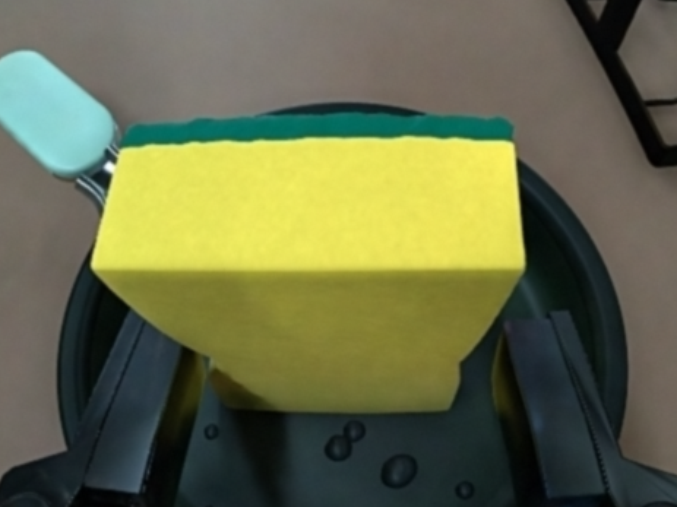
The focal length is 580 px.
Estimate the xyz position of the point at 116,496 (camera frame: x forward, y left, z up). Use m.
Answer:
(0.087, 0.038, -0.041)

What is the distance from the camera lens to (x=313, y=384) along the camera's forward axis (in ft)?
0.457

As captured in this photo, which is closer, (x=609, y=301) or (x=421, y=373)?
(x=421, y=373)

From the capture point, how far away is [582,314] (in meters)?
0.160

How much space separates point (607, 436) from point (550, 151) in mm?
149

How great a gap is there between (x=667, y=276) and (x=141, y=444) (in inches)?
7.22

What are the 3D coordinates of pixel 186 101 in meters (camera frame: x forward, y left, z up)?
(0.235, 0.066, 0.065)

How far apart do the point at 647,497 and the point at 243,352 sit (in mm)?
82

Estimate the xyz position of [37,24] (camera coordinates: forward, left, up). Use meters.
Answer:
(0.271, 0.168, 0.125)

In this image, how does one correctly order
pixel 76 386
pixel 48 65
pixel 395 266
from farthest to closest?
1. pixel 48 65
2. pixel 76 386
3. pixel 395 266

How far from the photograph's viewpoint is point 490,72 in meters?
0.235

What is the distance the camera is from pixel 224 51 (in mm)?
248

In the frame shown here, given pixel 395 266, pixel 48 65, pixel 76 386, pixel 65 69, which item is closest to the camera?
pixel 395 266

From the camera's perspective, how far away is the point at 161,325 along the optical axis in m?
0.105

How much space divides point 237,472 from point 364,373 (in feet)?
0.209

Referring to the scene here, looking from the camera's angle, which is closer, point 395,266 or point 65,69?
point 395,266

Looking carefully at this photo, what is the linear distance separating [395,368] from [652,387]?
0.345ft

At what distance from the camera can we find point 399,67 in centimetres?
23.8

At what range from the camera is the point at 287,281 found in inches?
3.36

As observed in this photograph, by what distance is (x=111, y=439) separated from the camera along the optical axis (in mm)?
94

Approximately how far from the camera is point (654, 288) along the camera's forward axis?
7.32 inches

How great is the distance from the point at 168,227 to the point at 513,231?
52 mm

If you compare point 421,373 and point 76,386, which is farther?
point 76,386
